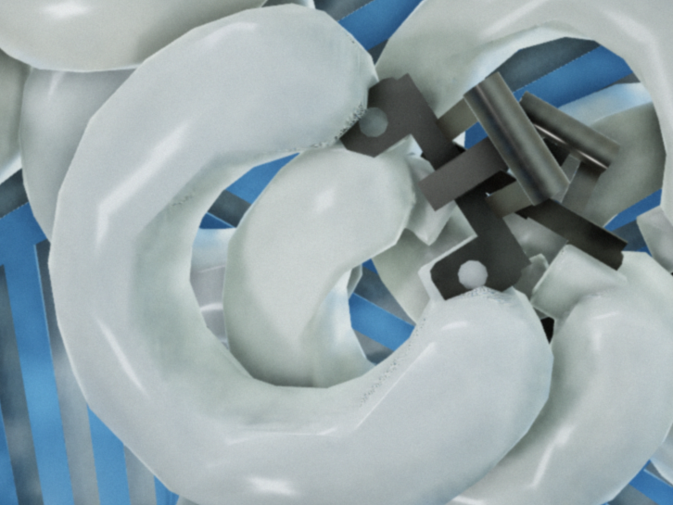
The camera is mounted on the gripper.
- Work out how far the float at pixel (132, 289) is from the camera's viewpoint. Round it.
- 6 cm
- Okay, the blue plastic basket at pixel (10, 246) versus the spot at pixel (195, 8): which one's closer to the camera?
- the spot at pixel (195, 8)
- Depth of the spot at pixel (627, 147) from the viewer? Round it.
- 8 cm
- I want to know how far the spot at pixel (148, 245) is from the camera. Round it.
- 6 cm
- Looking at this photo, what's the depth of the spot at pixel (265, 94)? Round it.
- 6 cm
- I want to know how far the spot at pixel (106, 123) is from the camera. Round it.
- 6 cm
